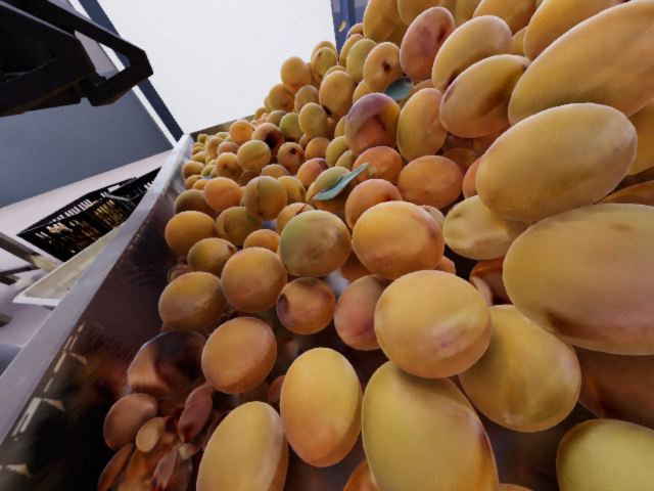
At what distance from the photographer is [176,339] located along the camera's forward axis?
11.3cm

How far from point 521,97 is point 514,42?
12.0 cm

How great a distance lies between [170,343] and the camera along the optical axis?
0.111 meters

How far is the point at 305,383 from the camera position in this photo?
7.7 centimetres

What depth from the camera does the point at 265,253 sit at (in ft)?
0.422

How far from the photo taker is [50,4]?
13.7 centimetres

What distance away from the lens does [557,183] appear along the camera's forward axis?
0.066m

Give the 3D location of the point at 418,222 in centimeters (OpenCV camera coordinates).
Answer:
(4.1, -1.0, 8.6)

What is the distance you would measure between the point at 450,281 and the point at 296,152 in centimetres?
24.3

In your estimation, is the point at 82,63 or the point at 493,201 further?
the point at 82,63

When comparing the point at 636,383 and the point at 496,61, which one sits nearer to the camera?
the point at 636,383

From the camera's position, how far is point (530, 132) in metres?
0.070

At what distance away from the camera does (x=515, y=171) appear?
72mm

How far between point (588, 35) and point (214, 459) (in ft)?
0.659

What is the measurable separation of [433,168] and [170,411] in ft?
0.708

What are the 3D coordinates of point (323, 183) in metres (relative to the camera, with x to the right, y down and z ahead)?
(-0.003, -0.051, 0.160)

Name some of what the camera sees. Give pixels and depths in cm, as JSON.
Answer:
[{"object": "yellow-orange apricot", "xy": [296, 68], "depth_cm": 26.5}, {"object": "ripe apricot", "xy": [241, 283], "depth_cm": 11.5}]
